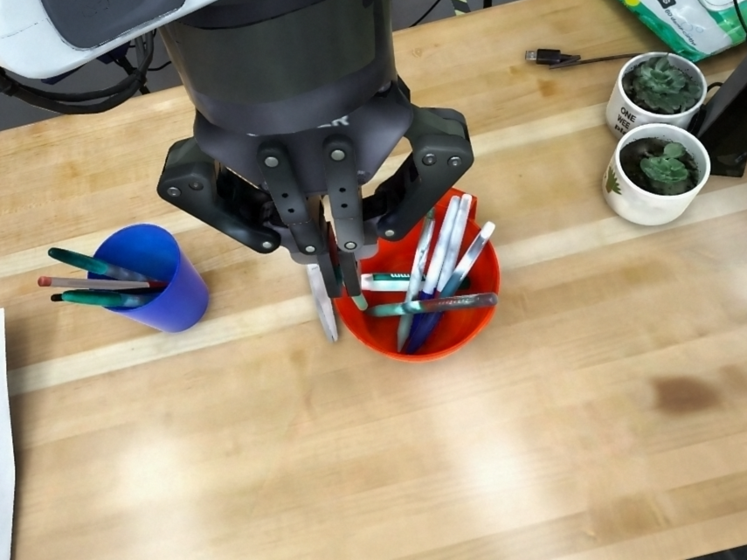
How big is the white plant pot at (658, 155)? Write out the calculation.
Actual size: about 9.5 cm
Edges: (632, 221), (679, 128)
Size in pixels = sqrt((679 - 632)^2 + (221 - 128)^2) = 104 px
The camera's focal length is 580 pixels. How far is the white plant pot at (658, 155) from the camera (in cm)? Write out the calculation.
Distance from the camera = focal length * actual size / size in pixels = 580 * 9.5 / 104 = 53.0 cm
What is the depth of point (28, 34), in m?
0.11
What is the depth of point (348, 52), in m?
0.17
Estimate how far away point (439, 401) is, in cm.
51.2
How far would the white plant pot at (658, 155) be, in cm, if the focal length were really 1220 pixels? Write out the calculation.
Distance from the camera = focal length * actual size / size in pixels = 1220 * 9.5 / 104 = 111.4 cm
